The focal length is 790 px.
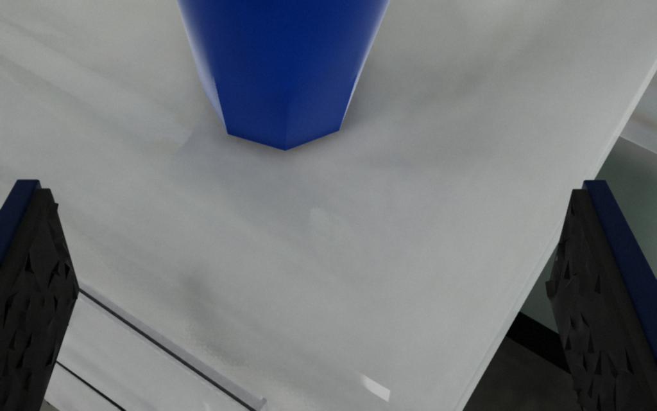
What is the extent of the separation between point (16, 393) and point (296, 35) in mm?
108

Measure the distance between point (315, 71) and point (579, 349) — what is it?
0.11 m

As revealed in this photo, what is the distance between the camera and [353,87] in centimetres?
22.9

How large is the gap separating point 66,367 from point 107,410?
0.254 ft

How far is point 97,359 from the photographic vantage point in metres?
0.52

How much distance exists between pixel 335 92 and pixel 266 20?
0.04 m

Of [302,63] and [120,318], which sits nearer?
[302,63]

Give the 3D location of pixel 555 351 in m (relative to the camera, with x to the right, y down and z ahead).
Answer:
(0.294, 0.189, 1.019)

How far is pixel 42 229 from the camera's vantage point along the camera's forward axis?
128 mm

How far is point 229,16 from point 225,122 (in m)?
0.05

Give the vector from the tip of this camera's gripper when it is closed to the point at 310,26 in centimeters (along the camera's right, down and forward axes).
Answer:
(-0.1, -4.9, 4.8)

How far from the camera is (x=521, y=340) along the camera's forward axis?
1.05 meters

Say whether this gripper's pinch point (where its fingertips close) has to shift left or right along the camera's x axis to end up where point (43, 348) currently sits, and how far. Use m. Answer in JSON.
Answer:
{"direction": "left", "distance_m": 0.044}

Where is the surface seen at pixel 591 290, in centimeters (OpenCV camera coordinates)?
(4.1, 1.3, 12.3)

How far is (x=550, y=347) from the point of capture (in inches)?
40.10

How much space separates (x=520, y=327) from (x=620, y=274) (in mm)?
947

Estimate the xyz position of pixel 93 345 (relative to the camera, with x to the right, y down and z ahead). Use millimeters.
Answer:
(-146, 87, 489)

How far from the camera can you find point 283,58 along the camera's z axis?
0.653 ft

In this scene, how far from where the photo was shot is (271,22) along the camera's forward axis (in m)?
0.19

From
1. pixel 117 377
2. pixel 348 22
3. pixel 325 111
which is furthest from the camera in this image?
pixel 117 377

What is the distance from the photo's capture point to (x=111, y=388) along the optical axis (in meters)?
0.54

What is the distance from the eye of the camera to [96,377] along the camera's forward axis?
1.782ft

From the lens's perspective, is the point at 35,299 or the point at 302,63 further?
the point at 302,63

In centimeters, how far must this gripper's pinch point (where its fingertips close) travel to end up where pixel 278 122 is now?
9.2

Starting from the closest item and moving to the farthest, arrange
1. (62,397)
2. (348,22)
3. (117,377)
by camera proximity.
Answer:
(348,22), (117,377), (62,397)

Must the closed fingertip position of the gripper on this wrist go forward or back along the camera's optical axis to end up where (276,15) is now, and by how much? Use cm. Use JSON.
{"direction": "forward", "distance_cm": 4.3}

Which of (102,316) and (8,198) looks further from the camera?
(102,316)
